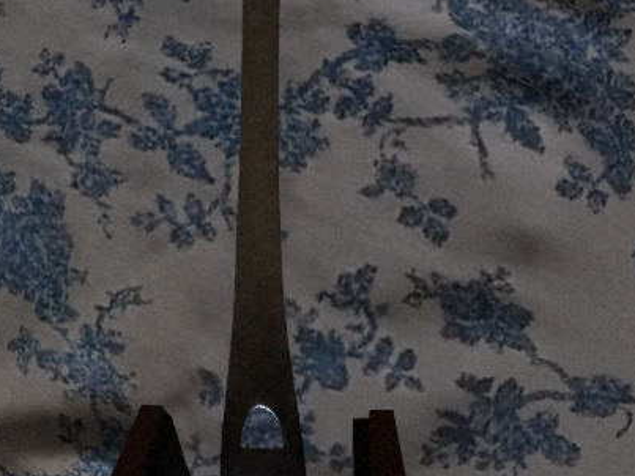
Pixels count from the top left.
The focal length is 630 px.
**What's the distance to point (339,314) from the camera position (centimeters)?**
~22.6 centimeters

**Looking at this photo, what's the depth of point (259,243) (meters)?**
~0.112 meters

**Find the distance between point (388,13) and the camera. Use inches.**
~8.8 inches

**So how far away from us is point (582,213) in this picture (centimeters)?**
~22.1 centimeters

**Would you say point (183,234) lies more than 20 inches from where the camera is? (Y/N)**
N

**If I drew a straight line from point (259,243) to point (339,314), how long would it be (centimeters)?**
~11.9 centimeters

